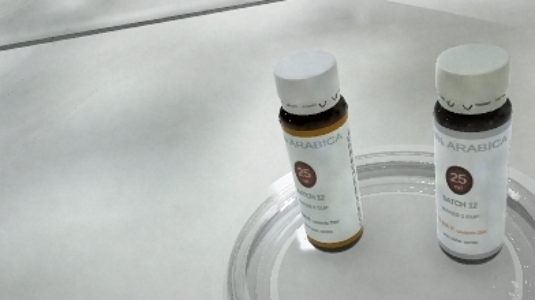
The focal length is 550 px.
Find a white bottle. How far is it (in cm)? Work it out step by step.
Location: (461, 228)
Endpoints: (435, 183), (507, 180)
Size in the image = √((507 - 435)² + (183 - 180)²) = 72 px
Physical size ≈ 2.3 cm
Distance = focal length × physical size / size in the image = 550 × 2.3 / 72 = 17.6 cm
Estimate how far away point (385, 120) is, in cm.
29.6
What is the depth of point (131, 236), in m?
0.255
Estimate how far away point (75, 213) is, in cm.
27.8
